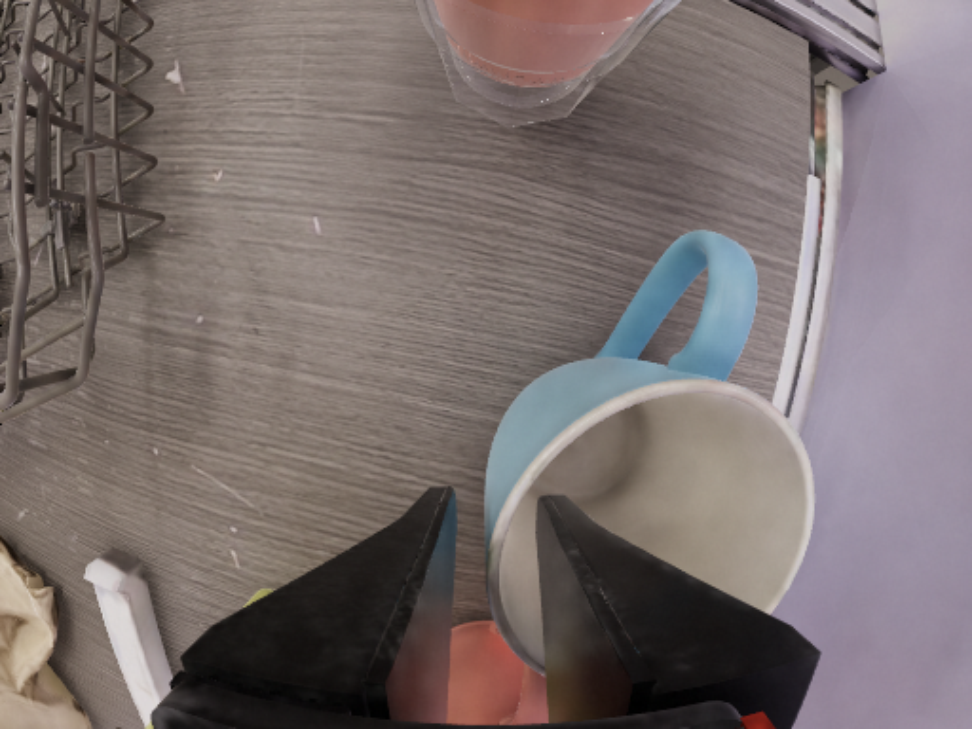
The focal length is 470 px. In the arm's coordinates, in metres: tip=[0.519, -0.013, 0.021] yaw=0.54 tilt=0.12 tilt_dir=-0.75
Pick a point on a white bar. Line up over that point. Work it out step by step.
White bar: at (114, 564)
Where the gripper would land: (490, 479)
Gap right in the image ≈ -0.205 m
Gap up in the image ≈ -0.073 m
Image right, in the arm's axes = (cos(yaw), sin(yaw)) = (cos(0.54), sin(0.54)) = (0.858, 0.514)
Image up, in the arm's axes = (-sin(yaw), cos(yaw)) = (-0.514, 0.858)
Move = gap right * image right + gap up * image up = -0.205 * (0.858, 0.514) + (-0.073) * (-0.514, 0.858) = (-0.138, -0.168) m
Goal = tip + move = (0.519, -0.013) + (-0.138, -0.168) = (0.381, -0.181) m
Length of the move = sqrt((-0.138)^2 + (-0.168)^2) = 0.217 m
Lined up already (within 0.02 m)? 0.217 >= 0.02, so no
